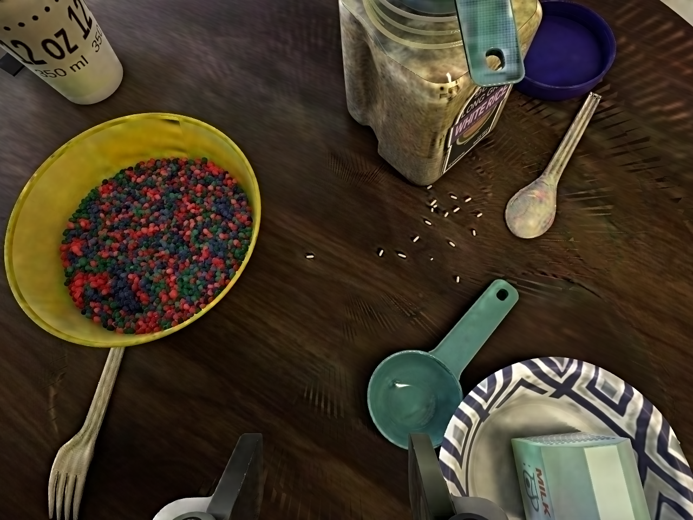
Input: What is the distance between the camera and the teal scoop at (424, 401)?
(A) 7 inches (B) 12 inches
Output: B
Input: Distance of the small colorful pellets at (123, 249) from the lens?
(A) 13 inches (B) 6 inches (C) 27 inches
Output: A
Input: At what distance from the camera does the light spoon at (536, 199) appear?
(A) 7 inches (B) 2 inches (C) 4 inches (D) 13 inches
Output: D
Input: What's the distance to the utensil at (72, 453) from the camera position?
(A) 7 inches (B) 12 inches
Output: B
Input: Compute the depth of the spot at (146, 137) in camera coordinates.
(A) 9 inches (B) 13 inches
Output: B
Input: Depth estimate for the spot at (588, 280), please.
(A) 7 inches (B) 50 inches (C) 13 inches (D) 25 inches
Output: C
